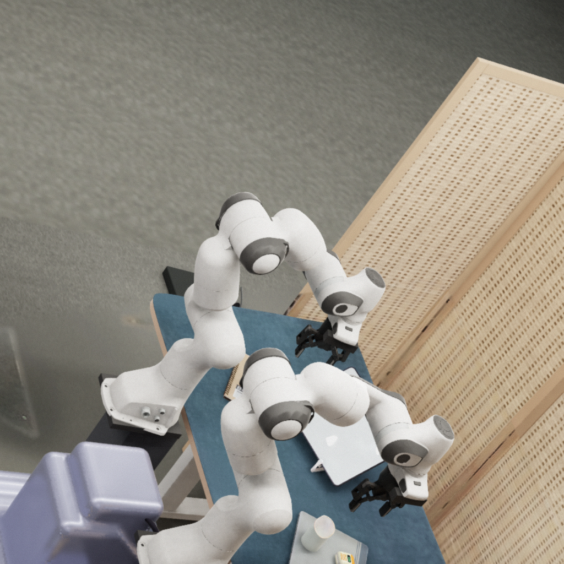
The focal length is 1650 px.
Now find how far point <215, 563> is from the white container @ <323, 527>.
A) 96 cm
B) 442 cm
C) 45 cm
D) 206 cm
Answer: C
Depth comparison between point <476, 384> and the white container @ <323, 527>: which is farther?
A) the white container @ <323, 527>
B) point <476, 384>
Answer: B
Camera-to-point <87, 546> range?
A) 201 cm
B) 100 cm
C) 50 cm
D) 404 cm
Answer: D
Work out how far point <437, 270> is from the camera's viewpoint.
A) 504 cm
B) 1039 cm
Answer: A
